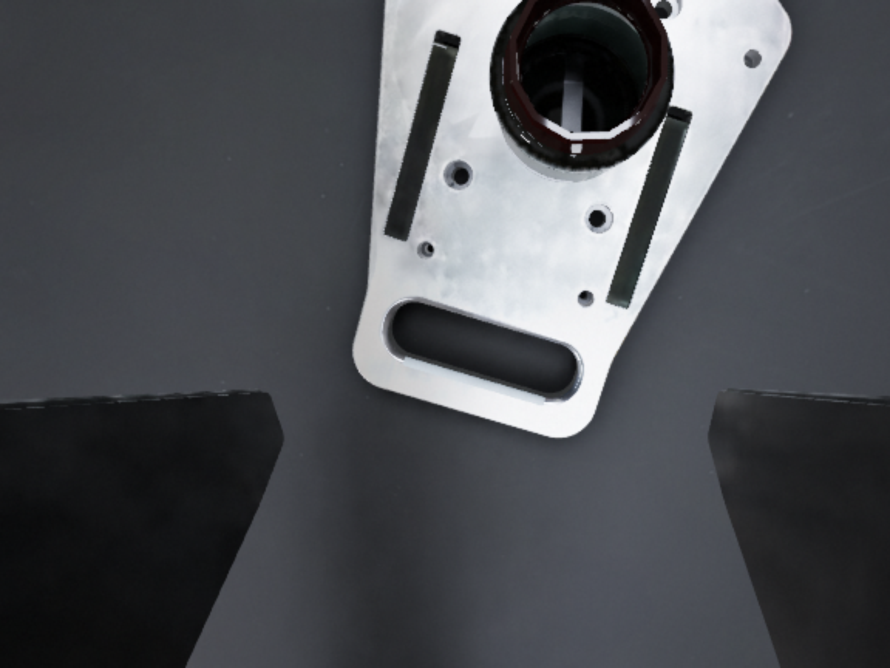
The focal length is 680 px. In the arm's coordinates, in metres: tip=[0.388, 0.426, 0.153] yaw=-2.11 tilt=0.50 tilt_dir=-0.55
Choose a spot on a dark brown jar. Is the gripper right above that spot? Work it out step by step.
Dark brown jar: pixel (564, 101)
Going straight down, the gripper lands at: (517, 284)
Error right in the picture ≈ 0.022 m
Error up in the picture ≈ 0.084 m
Picture right, in the arm's axes = (cos(yaw), sin(yaw)) = (cos(-2.11), sin(-2.11)) = (-0.513, -0.858)
Picture up, in the arm's axes = (-sin(yaw), cos(yaw)) = (0.858, -0.513)
Move = error right × picture right + error up × picture up = 0.022 × (-0.513, -0.858) + 0.084 × (0.858, -0.513) = (0.061, -0.062) m
Goal = tip + move = (0.388, 0.426) + (0.061, -0.062) = (0.449, 0.364) m
Length of the move = √(0.061² + (-0.062)²) = 0.087 m
Lined up (within 0.02 m)? 0.087 ≥ 0.02, so no
